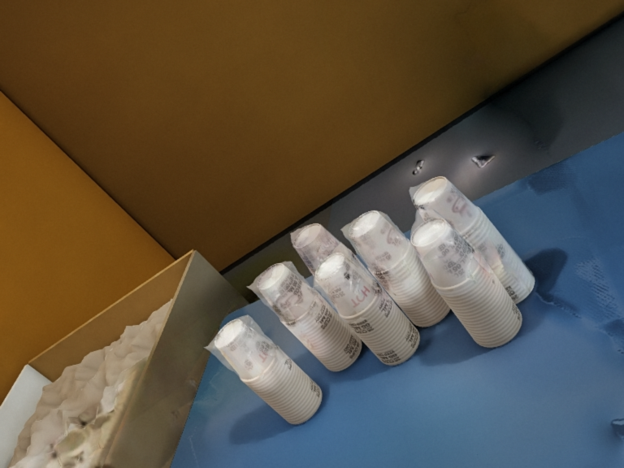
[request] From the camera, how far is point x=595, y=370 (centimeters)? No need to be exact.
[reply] 57
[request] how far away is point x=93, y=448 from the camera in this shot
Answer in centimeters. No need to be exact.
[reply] 95
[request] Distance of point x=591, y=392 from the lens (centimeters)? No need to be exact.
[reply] 55
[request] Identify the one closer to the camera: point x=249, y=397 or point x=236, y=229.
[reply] point x=249, y=397
